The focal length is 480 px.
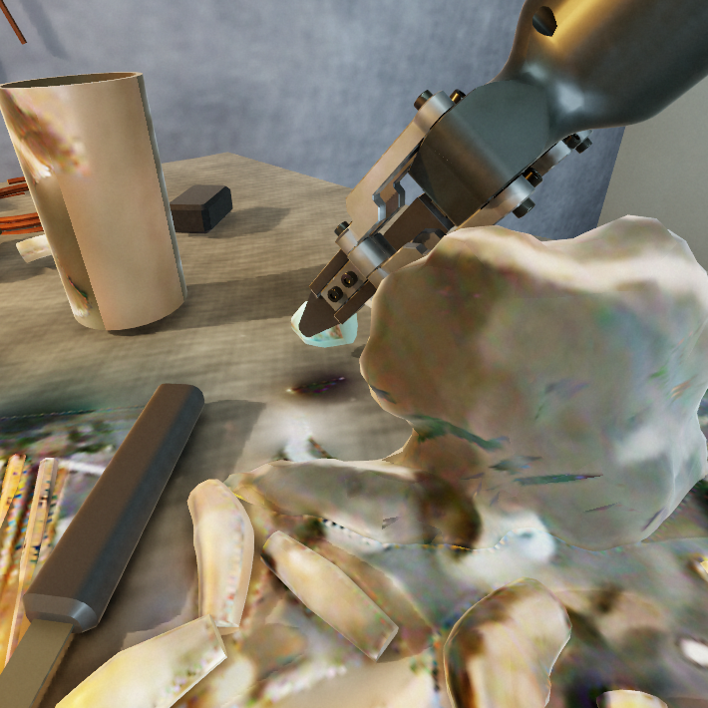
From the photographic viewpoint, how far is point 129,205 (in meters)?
0.238

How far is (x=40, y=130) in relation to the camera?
204 millimetres

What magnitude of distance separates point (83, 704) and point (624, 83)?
0.644ft

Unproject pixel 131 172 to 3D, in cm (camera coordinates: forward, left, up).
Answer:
(23.2, 11.7, 9.5)

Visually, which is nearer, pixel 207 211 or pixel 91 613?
pixel 91 613

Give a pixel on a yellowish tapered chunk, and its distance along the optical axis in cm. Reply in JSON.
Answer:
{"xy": [100, 704], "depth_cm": 11.1}

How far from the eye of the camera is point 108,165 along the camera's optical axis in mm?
222

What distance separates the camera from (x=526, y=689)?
4.65 inches

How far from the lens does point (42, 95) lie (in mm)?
196

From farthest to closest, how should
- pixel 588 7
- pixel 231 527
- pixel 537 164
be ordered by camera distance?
pixel 537 164
pixel 231 527
pixel 588 7

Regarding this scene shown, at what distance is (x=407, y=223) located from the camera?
0.223 metres

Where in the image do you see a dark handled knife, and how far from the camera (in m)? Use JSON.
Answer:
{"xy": [150, 448], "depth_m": 0.172}

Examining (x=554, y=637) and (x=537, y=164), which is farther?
(x=537, y=164)

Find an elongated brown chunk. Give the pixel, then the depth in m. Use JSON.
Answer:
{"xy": [502, 665], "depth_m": 0.120}

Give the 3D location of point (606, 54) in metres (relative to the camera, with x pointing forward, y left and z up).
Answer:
(0.118, -0.059, 0.072)

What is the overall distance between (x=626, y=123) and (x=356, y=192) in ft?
0.240

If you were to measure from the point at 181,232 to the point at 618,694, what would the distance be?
1.420 ft

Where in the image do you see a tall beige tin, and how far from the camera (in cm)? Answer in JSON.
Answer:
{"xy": [83, 184], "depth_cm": 22.1}

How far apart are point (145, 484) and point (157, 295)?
0.146 m

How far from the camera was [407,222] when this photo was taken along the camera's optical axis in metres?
0.223

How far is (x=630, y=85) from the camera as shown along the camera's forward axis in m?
0.123
